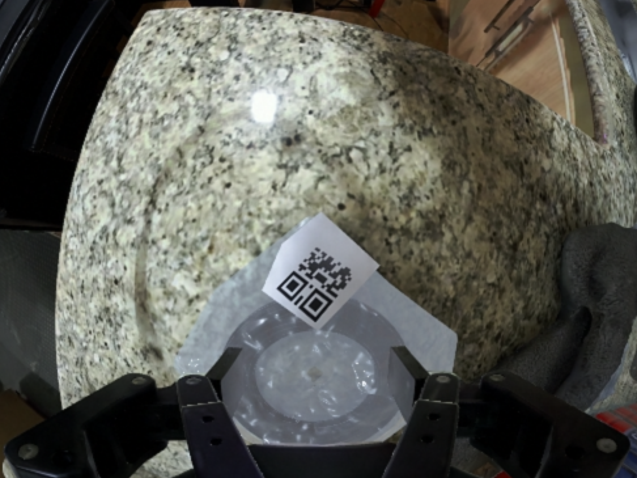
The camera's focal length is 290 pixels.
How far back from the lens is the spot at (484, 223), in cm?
Roughly 20.0 cm.

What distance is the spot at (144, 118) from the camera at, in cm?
Roughly 19.4 cm.

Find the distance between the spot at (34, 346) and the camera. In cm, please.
Roughly 100.5 cm.

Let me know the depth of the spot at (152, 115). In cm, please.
Roughly 19.4 cm.

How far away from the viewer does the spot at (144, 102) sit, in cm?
Roughly 19.4 cm.

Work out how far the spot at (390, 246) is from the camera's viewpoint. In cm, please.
Roughly 19.8 cm.

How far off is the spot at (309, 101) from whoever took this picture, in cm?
Roughly 19.7 cm.

